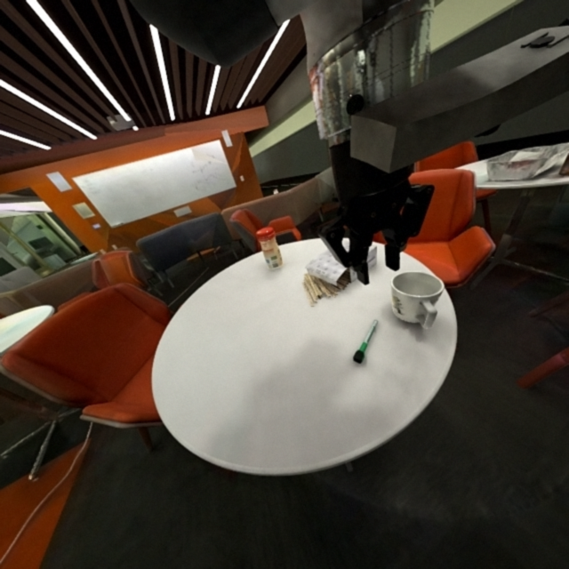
* **range the orange chair @ 74,348 to the white mug @ 416,308:** 1.290 meters
* **front-most of the spot at 244,455, the creamer bottle @ 276,256:** the spot at 244,455
* **the spot at 277,498 depth (from camera):** 0.752 meters
* **camera range to the orange chair @ 74,348:** 0.788 meters
* **shallower of the white mug @ 416,308 and the spot at 117,352:** the white mug @ 416,308
* **the spot at 156,549 depth value:** 0.725 meters
